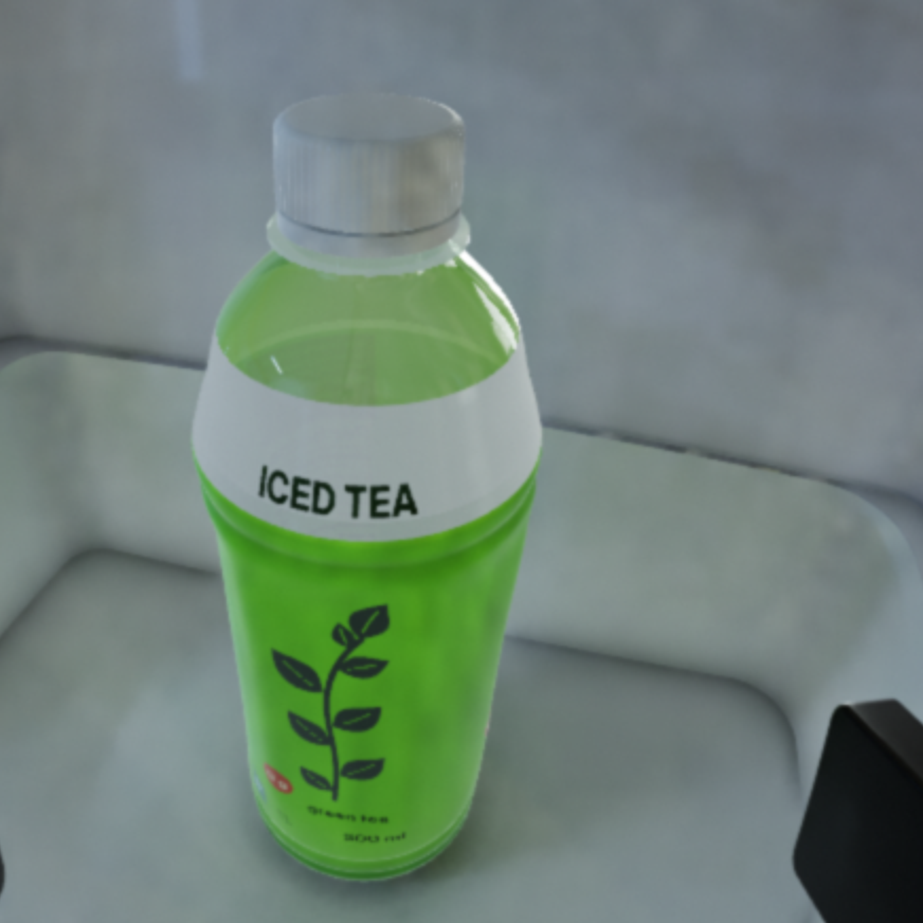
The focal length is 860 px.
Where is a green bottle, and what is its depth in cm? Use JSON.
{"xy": [426, 405], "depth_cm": 12.8}
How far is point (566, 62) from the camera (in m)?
0.178
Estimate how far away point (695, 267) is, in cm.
20.3
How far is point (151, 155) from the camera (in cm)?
22.4
